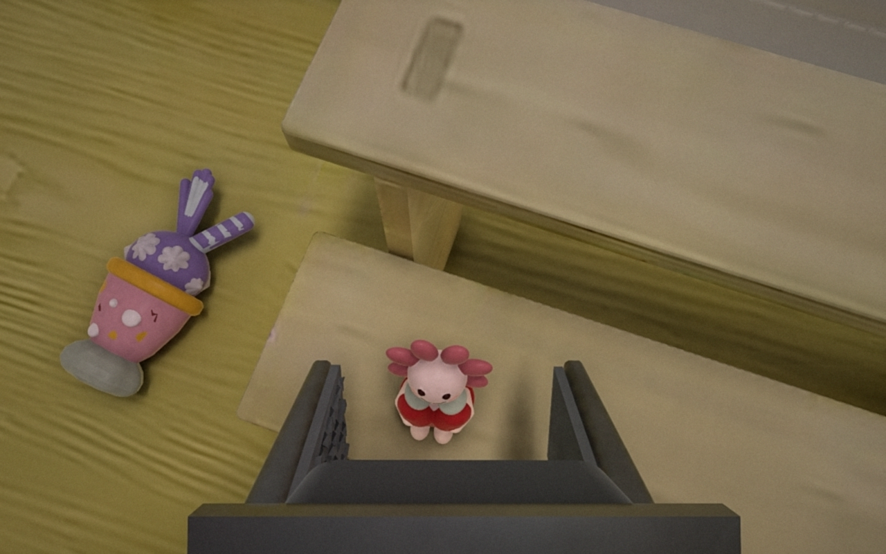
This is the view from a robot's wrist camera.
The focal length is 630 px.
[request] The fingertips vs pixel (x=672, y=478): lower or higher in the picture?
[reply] higher
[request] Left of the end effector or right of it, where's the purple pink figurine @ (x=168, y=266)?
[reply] left
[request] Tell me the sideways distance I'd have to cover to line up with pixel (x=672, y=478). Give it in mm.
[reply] right 65 mm
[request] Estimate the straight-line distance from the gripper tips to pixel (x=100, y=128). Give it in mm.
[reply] 288 mm
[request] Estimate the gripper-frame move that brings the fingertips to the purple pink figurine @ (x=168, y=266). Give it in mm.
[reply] left 121 mm; down 17 mm; forward 135 mm
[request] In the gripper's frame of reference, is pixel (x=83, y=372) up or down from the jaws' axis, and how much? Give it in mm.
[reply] down 54 mm
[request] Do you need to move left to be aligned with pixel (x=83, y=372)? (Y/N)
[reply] Y
